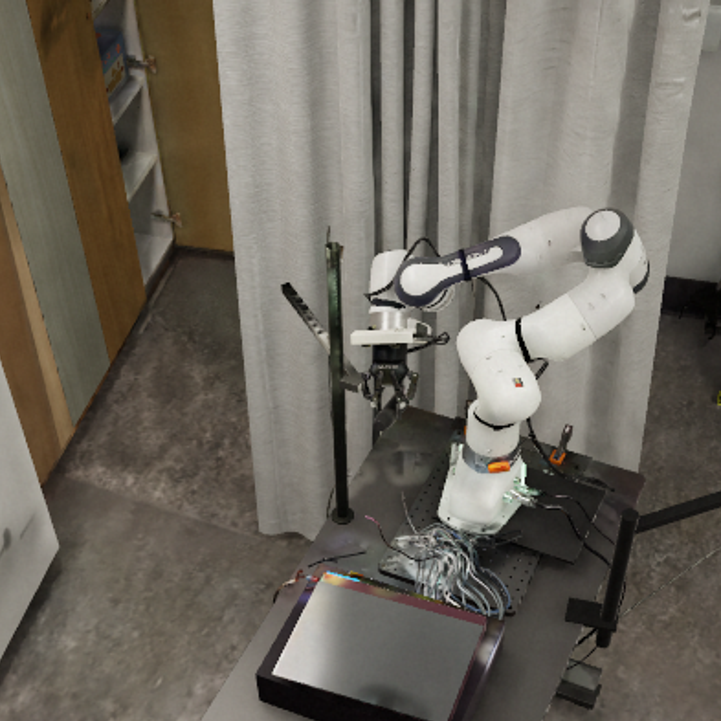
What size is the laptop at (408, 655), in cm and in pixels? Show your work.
Physical span ~ 34.7 cm
Opposite edges: (297, 622), (469, 673)
Span in the image = sqrt((469 - 297)**2 + (673 - 622)**2) = 179 px
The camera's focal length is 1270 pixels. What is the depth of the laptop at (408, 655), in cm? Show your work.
Depth = focal length * physical span / span in the image = 1270 * 34.7 / 179 = 246.2 cm
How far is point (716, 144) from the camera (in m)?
3.856
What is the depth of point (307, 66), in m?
2.666
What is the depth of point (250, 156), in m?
2.862
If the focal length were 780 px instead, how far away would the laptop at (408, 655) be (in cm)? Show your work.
Depth = focal length * physical span / span in the image = 780 * 34.7 / 179 = 151.2 cm
